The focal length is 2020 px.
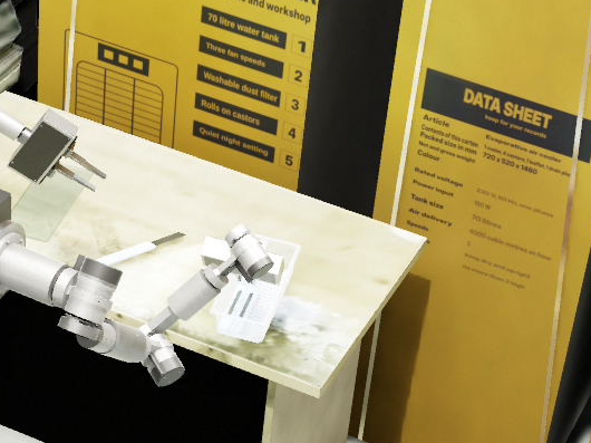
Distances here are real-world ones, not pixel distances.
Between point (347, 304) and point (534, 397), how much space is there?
2.271 ft

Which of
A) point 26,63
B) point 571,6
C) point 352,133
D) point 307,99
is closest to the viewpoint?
point 571,6

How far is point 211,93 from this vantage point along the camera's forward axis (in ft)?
15.300

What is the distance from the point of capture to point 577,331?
15.448 feet

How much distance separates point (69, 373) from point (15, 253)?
1.170 meters

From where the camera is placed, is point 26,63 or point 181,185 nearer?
point 181,185

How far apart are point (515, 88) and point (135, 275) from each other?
91.0 cm

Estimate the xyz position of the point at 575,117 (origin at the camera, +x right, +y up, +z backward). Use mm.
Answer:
(600, 222, -4318)

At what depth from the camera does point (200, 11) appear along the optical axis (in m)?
4.553

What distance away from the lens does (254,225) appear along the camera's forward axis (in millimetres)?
4505

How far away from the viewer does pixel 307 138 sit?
15.258 feet

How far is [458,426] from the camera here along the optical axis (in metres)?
4.929

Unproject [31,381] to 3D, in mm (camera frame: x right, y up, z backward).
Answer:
(-638, -386, -4882)

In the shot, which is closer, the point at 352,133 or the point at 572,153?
the point at 572,153

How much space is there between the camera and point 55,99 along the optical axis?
16.016ft

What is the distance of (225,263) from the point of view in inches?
152.75

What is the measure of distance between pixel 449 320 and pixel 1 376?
1.101 m
